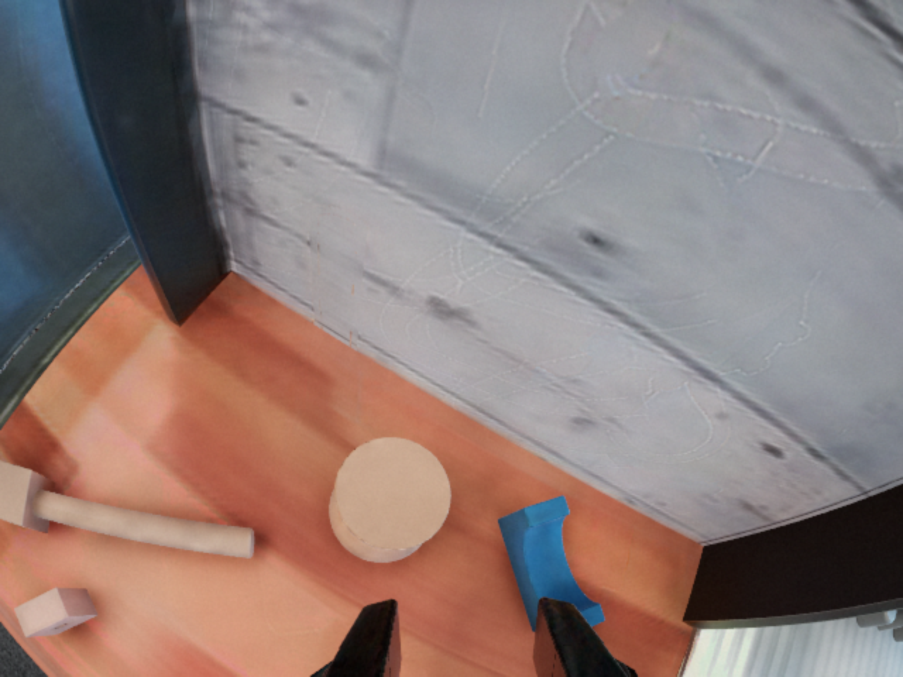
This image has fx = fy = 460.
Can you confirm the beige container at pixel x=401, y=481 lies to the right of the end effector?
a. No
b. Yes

a

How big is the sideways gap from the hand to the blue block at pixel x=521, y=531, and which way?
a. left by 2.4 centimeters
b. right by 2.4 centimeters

b

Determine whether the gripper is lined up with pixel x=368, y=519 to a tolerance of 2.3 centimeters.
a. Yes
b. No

b

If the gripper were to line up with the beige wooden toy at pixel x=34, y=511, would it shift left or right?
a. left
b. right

a

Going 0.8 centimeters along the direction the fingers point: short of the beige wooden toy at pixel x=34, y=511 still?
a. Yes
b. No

a

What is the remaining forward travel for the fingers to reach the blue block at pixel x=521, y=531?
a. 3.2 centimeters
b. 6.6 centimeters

b

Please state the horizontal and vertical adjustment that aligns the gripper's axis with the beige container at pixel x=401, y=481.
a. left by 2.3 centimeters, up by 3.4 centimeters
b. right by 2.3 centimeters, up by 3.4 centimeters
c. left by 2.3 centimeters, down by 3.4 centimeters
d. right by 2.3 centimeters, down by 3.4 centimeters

a

